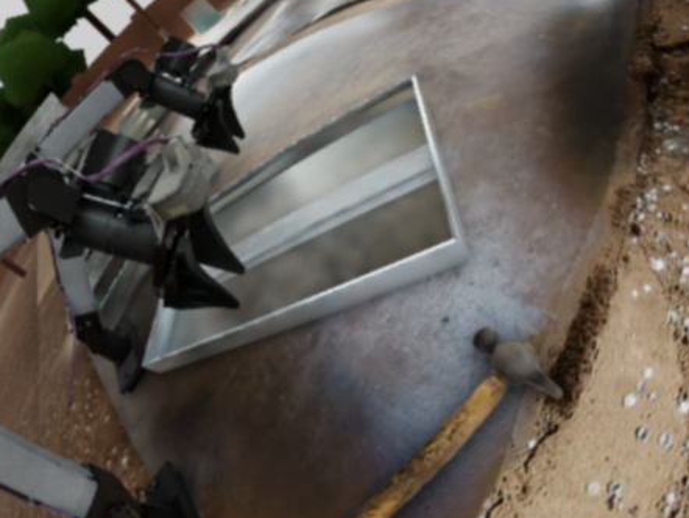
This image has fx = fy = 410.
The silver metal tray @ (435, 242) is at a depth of 0.474 m.
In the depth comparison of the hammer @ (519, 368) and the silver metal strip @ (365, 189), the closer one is the hammer.
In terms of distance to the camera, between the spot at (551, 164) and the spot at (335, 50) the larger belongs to the spot at (335, 50).
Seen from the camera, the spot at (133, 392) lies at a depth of 0.719 m.
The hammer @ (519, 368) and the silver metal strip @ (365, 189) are 0.365 m apart.
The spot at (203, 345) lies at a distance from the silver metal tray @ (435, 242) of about 0.372 m.
